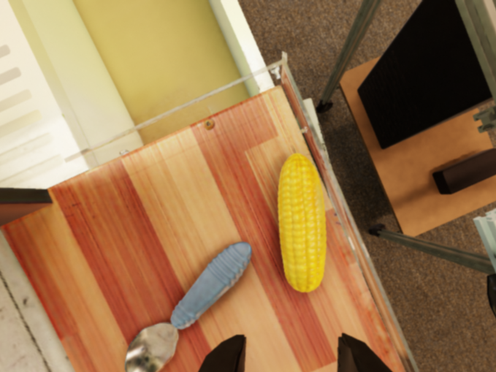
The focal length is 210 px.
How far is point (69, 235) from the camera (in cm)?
16.6
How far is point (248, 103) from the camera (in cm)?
16.3
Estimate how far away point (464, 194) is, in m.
0.52
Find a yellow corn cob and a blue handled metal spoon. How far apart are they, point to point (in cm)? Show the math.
Yellow corn cob: pixel (302, 262), depth ≈ 13.8 cm
Blue handled metal spoon: pixel (234, 263), depth ≈ 15.4 cm
Gap in the image plane ≈ 4.8 cm
Depth gap = 15.4 − 13.8 = 1.6 cm
Distance = √(gap in the image plane² + depth gap²) = √(4.8² + 1.6²) = 5.1 cm
